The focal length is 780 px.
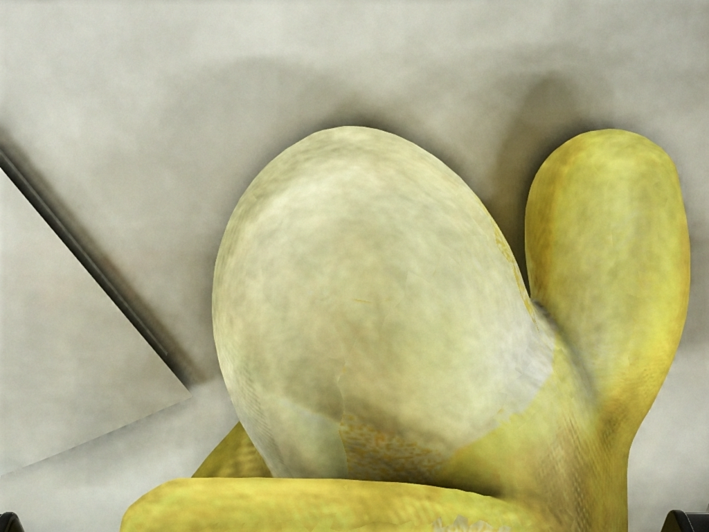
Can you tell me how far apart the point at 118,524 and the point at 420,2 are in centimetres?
12.6

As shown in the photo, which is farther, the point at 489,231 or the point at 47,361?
the point at 47,361

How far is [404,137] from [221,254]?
0.119 ft

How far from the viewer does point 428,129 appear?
0.389 feet

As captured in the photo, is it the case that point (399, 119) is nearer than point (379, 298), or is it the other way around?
point (379, 298)

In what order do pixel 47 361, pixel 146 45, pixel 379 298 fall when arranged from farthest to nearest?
1. pixel 47 361
2. pixel 146 45
3. pixel 379 298

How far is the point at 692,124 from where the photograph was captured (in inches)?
4.75

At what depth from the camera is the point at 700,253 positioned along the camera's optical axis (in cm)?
13.6

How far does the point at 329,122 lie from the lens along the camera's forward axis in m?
0.12

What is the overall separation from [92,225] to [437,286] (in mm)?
63

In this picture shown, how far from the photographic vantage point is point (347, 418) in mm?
90

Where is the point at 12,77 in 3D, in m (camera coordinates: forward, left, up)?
(0.110, 0.048, 0.026)

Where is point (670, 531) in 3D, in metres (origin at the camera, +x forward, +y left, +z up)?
(0.103, -0.041, -0.035)

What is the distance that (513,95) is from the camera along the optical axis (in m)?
0.12

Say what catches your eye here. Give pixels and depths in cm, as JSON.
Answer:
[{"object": "yellow toy", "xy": [366, 368], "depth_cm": 8.8}]

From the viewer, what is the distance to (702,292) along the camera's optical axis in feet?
0.46

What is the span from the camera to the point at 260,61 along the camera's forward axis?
111 millimetres
